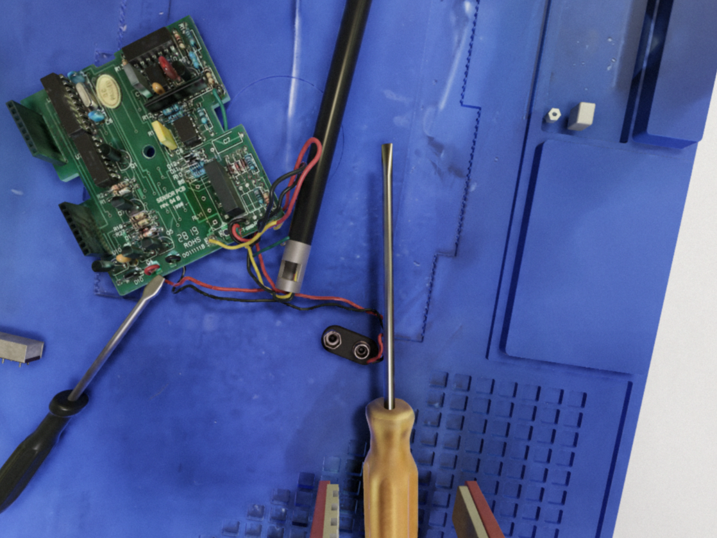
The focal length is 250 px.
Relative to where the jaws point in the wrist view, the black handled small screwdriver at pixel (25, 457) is 0.009 m up.
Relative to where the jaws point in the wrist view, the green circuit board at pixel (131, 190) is 0.108 m up.
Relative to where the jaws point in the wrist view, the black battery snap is 0.047 m up.
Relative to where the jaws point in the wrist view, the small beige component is 0.046 m up.
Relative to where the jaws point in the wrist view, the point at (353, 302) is 0.064 m up.
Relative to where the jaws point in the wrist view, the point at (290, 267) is 0.079 m up.
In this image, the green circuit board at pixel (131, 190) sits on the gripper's left.
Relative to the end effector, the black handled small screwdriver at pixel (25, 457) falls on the left.
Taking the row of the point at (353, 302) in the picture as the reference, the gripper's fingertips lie below it.
